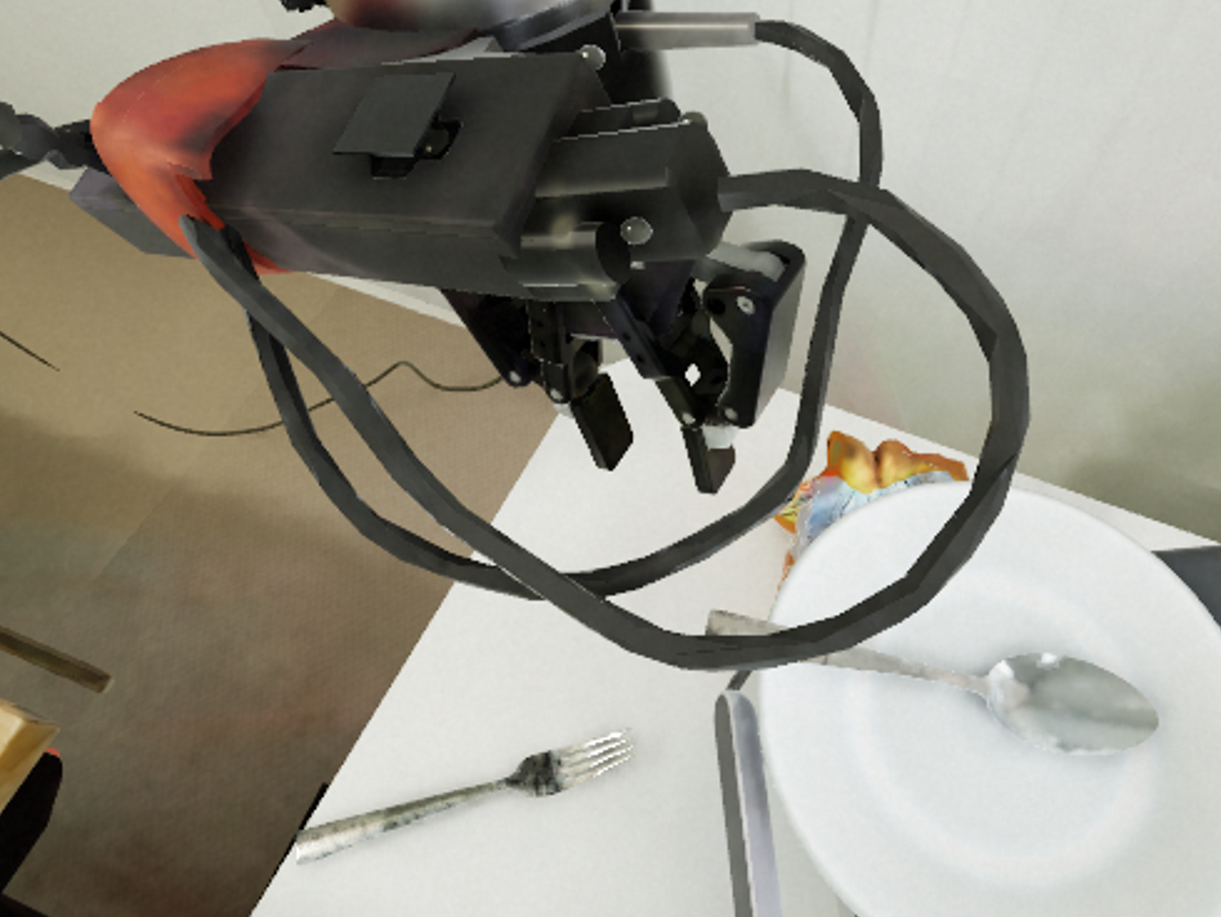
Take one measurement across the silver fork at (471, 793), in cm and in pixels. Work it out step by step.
Real size: about 19.7 cm
Endpoints: (296, 843), (624, 751)
Size in the image = sqrt((624 - 296)^2 + (843 - 751)^2) = 341 px
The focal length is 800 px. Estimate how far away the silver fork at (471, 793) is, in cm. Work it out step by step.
Distance = focal length * real size / size in the image = 800 * 19.7 / 341 = 46.2 cm
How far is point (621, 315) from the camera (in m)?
0.251
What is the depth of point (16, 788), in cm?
51.8
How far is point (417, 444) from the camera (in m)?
1.472
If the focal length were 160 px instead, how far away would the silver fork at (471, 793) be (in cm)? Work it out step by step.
Distance = focal length * real size / size in the image = 160 * 19.7 / 341 = 9.2 cm
